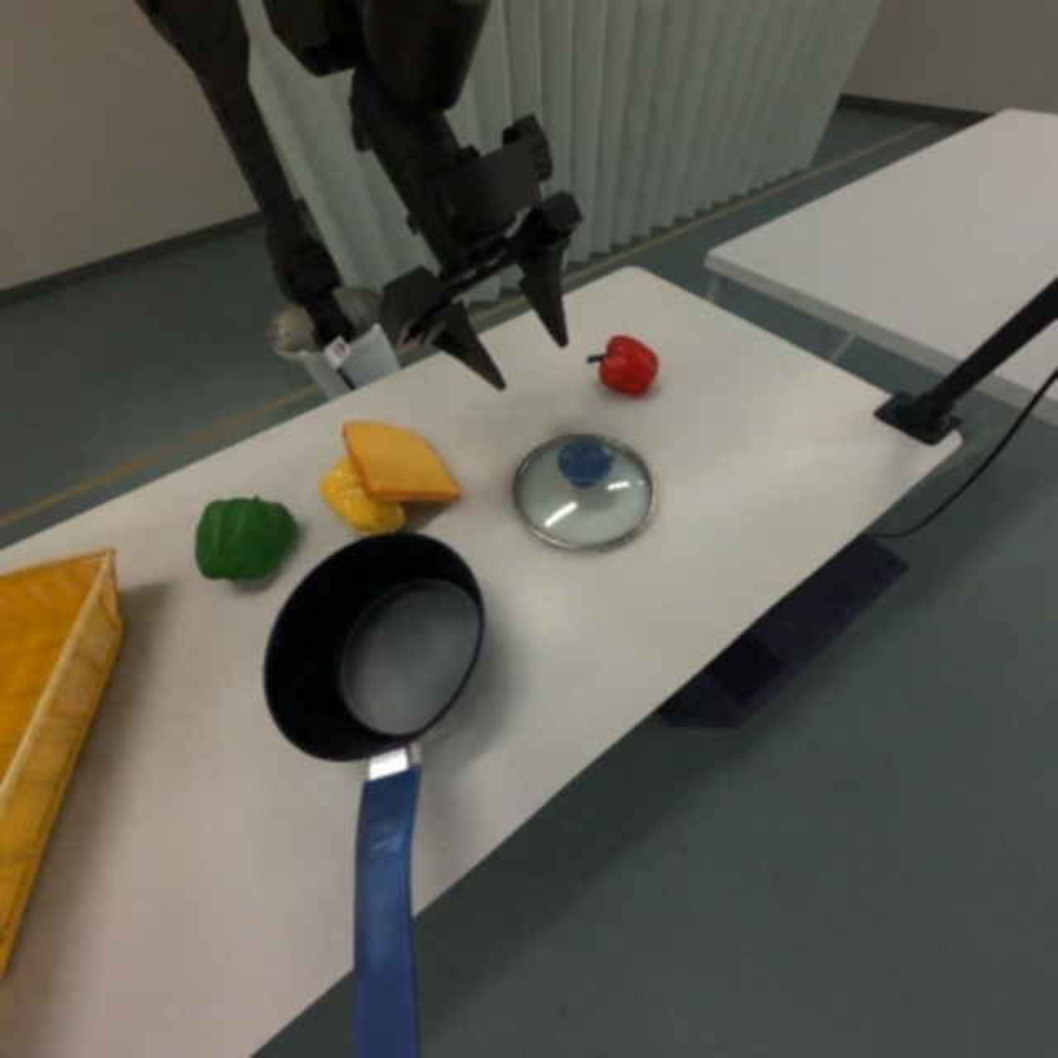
1. width of the clear glass lid at (574,478)?
About 170 mm
2. How far back from the lens is the red bell pepper at (620,366)?
About 464 mm
